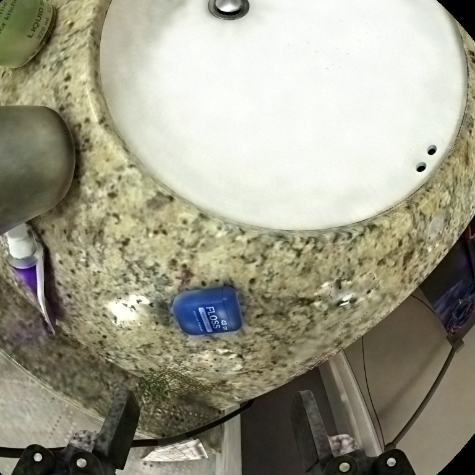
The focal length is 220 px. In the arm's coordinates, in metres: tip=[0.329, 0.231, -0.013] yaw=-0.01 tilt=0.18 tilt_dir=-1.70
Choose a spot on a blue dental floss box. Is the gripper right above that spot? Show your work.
Blue dental floss box: at (205, 311)
Where the gripper would land: (218, 300)
Offset right in the picture ≈ -0.010 m
Offset up in the picture ≈ -0.010 m
Picture right, in the arm's axes = (cos(yaw), sin(yaw)) = (cos(-0.01), sin(-0.01)) = (1.000, -0.010)
Picture up, in the arm's axes = (-sin(yaw), cos(yaw)) = (0.010, 1.000)
Move = offset right × picture right + offset up × picture up = -0.010 × (1.000, -0.010) + (-0.010) × (0.010, 1.000) = (-0.010, -0.010) m
Goal = tip + move = (0.329, 0.231) + (-0.010, -0.010) = (0.319, 0.221) m
Distance to move = √((-0.010)² + (-0.010)²) = 0.014 m
Lined up (within 0.02 m)? 0.014 < 0.02, so yes
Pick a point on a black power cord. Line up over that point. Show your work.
Black power cord: at (172, 453)
Where the gripper would land: (218, 300)
Offset right in the picture ≈ -0.048 m
Offset up in the picture ≈ -0.166 m
Picture right, in the arm's axes = (cos(yaw), sin(yaw)) = (cos(-0.01), sin(-0.01)) = (1.000, -0.010)
Picture up, in the arm's axes = (-sin(yaw), cos(yaw)) = (0.010, 1.000)
Move = offset right × picture right + offset up × picture up = -0.048 × (1.000, -0.010) + (-0.166) × (0.010, 1.000) = (-0.050, -0.166) m
Goal = tip + move = (0.329, 0.231) + (-0.050, -0.166) = (0.279, 0.065) m
Distance to move = √((-0.050)² + (-0.166)²) = 0.173 m
Lined up before moving (within 0.02 m)? 0.173 ≥ 0.02, so no
